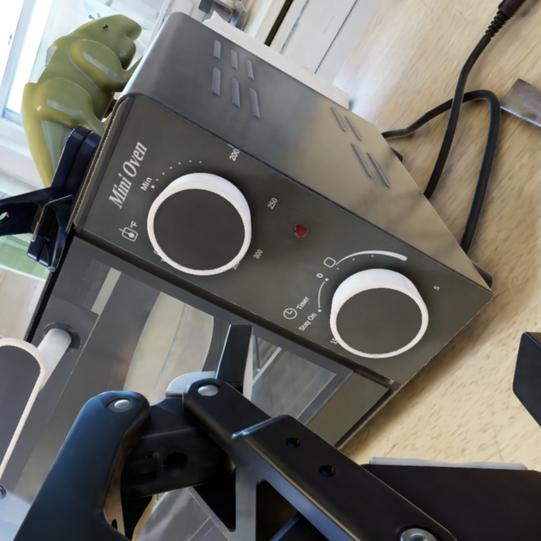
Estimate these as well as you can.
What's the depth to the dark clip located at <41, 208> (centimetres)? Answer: 23.8
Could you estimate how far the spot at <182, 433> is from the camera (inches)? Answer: 4.3
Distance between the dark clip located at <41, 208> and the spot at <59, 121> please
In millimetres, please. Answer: 84
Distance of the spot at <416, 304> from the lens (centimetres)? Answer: 21.6
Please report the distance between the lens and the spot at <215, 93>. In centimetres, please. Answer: 24.3
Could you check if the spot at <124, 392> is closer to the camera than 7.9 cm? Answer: No
